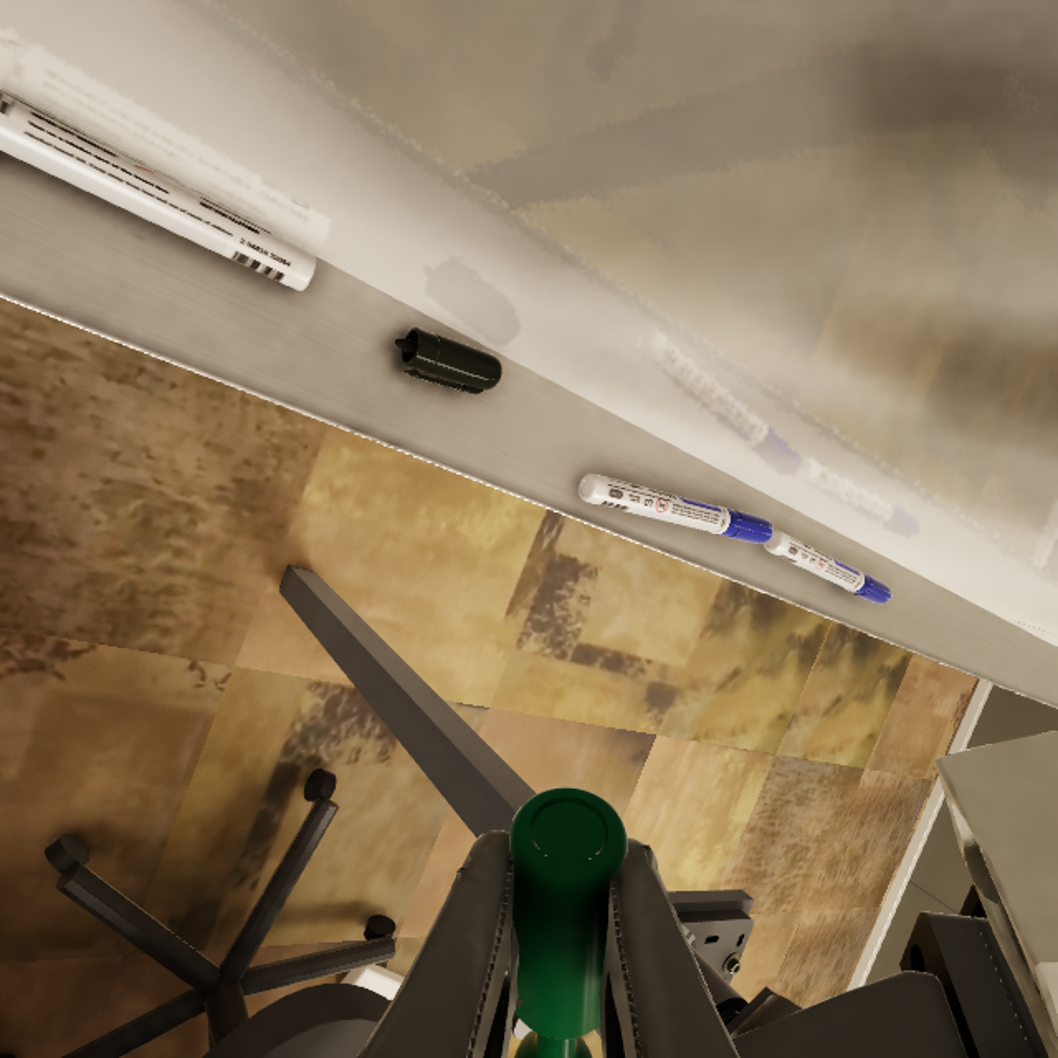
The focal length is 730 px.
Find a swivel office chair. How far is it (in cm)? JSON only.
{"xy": [334, 1030], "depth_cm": 81.0}
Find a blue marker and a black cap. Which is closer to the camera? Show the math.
Blue marker: at (589, 486), depth ≈ 35.5 cm
Black cap: at (428, 352), depth ≈ 28.6 cm
Comparison: 28.6 < 35.5
Answer: black cap
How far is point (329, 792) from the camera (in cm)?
122.3
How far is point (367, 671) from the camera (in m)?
0.839
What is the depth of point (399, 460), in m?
1.198
